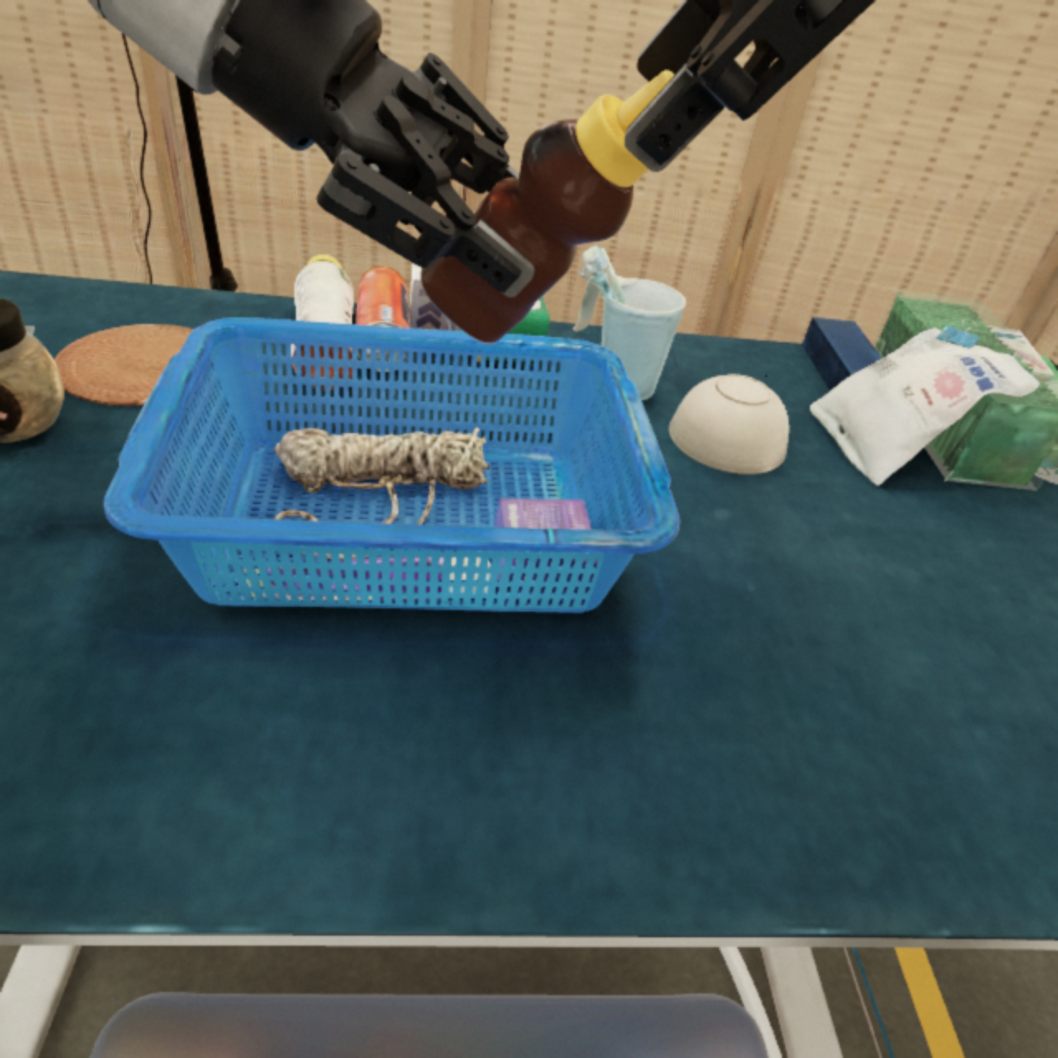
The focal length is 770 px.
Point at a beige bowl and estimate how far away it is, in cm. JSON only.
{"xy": [746, 409], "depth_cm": 70.5}
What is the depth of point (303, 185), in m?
1.365
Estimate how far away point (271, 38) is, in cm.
33.0
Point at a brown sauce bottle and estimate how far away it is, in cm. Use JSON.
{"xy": [576, 205], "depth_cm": 36.2}
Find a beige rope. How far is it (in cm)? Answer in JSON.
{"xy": [445, 460], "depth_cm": 62.3}
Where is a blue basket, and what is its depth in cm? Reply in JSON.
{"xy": [167, 463], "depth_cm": 49.8}
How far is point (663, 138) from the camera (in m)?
0.317
